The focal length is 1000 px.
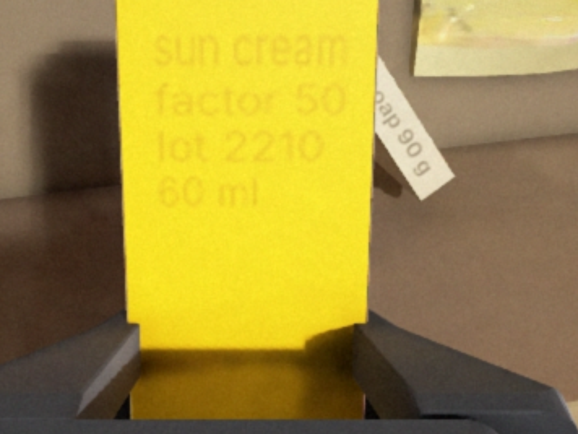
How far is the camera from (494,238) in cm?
40.8

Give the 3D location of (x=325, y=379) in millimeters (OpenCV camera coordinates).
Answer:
(6, 28, 170)

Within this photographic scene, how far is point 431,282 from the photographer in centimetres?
37.4

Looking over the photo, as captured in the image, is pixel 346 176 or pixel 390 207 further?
pixel 390 207

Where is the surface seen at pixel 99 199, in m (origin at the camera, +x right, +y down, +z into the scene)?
(-0.089, -0.008, 0.467)

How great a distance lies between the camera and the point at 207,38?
15.3 cm

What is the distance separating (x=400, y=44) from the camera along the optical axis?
0.493 meters

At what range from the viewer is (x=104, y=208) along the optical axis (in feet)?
1.492

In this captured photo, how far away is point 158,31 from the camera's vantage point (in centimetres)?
15.3

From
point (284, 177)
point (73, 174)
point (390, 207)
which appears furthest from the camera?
point (73, 174)

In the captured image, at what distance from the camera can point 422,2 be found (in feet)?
1.565

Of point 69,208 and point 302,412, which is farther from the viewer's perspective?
point 69,208

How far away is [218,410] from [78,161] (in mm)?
322

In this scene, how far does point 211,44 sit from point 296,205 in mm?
29

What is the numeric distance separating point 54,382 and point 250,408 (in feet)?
0.170

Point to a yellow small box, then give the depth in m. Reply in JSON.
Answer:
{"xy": [278, 135], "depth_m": 0.158}

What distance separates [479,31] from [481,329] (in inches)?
7.57

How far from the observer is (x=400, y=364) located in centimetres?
13.8
